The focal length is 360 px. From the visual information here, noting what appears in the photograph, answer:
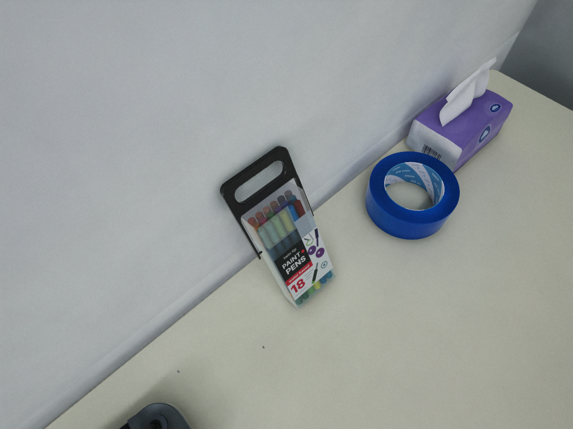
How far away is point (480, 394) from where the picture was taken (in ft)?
1.333

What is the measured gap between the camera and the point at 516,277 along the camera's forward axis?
1.540 feet

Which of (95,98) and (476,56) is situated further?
(476,56)

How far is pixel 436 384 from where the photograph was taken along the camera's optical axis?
414mm

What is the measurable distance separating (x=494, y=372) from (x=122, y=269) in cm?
42.0

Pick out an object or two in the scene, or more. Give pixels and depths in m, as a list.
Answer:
- blue tape roll (441,187): 0.496 m
- purple tissue pack (484,111): 0.521 m
- marker pen case (298,283): 0.431 m

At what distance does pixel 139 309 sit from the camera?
0.400 meters

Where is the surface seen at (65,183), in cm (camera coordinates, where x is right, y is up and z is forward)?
(-14.2, 2.0, 23.3)

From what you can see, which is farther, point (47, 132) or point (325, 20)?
point (325, 20)

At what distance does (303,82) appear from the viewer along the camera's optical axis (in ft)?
1.083

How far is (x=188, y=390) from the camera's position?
425 mm

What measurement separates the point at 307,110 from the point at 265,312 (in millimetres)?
257

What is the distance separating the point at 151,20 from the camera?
0.663 feet

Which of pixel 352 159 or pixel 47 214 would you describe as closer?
pixel 47 214

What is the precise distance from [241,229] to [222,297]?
14.6 cm

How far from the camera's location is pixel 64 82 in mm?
193

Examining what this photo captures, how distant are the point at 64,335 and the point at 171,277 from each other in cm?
11.0

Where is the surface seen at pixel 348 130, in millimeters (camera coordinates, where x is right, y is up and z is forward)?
(77, 106, 455)
